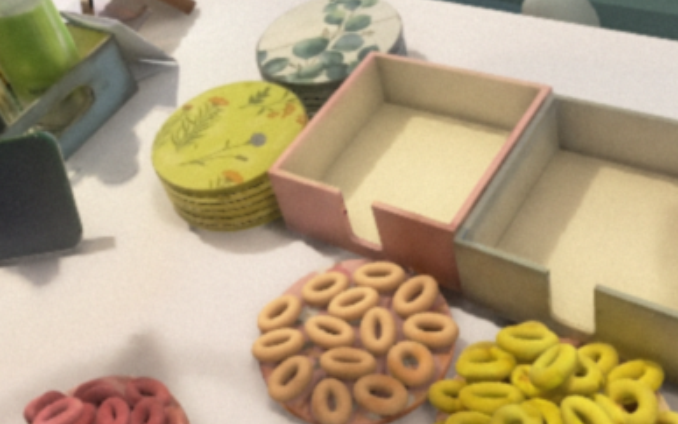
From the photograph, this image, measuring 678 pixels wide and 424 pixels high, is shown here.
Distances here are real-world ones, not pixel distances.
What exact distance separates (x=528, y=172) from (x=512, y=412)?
144 mm

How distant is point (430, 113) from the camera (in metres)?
0.559

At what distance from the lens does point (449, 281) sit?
47.3 centimetres

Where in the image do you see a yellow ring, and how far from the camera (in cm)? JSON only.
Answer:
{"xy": [545, 367], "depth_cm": 40.4}

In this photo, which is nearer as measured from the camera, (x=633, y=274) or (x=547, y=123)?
(x=633, y=274)

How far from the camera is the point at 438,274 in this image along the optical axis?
1.553 feet

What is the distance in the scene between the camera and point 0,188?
0.538m

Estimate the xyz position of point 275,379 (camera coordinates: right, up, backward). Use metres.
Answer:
(-0.032, -0.082, -0.443)

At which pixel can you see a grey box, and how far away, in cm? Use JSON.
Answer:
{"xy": [654, 202], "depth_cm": 47.7}

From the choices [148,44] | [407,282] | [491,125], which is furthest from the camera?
[148,44]

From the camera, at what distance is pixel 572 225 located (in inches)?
18.80

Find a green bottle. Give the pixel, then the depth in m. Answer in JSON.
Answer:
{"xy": [28, 51], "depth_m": 0.587}

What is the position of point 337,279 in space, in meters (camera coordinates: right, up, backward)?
(-0.002, -0.036, -0.479)

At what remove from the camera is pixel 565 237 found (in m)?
0.473

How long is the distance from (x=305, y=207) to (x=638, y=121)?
0.590 feet

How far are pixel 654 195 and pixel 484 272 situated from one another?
0.109m

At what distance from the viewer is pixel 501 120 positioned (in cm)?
53.0

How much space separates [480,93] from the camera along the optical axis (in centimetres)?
52.3

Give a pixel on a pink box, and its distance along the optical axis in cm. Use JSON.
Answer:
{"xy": [379, 158], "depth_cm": 54.1}

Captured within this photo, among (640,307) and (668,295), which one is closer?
(640,307)

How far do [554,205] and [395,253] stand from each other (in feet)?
0.291

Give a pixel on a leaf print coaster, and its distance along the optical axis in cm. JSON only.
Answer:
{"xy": [339, 37], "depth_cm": 58.8}
